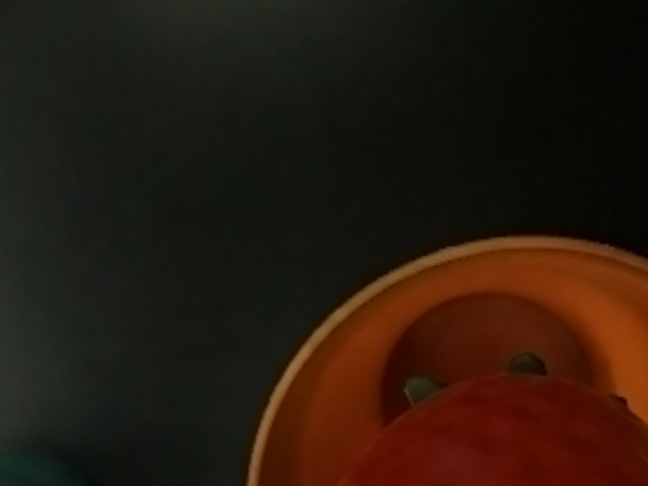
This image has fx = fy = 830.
### Which is at a greater distance from the camera, point (306, 372) or point (466, 372)?
point (466, 372)

### Looking at this photo, what's the depth of point (10, 268)? A rough figure will do.
21 centimeters

### What is the depth value of point (221, 285)? A rough figure will do.
20 centimeters

